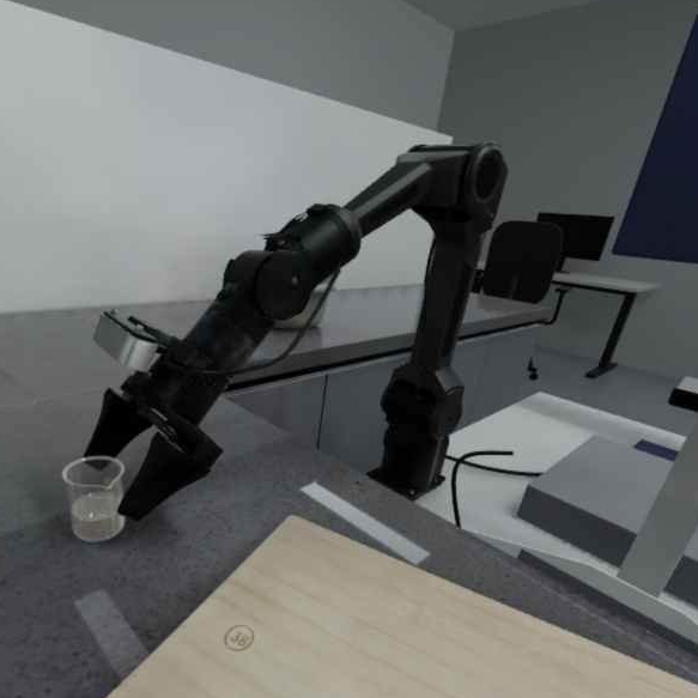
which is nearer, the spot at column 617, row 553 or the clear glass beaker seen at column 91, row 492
clear glass beaker seen at column 91, row 492
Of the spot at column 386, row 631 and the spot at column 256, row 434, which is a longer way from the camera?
spot at column 256, row 434
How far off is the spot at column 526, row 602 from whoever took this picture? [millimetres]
368
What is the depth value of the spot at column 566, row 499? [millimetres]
626
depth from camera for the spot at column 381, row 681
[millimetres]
252
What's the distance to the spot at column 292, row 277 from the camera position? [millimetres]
409
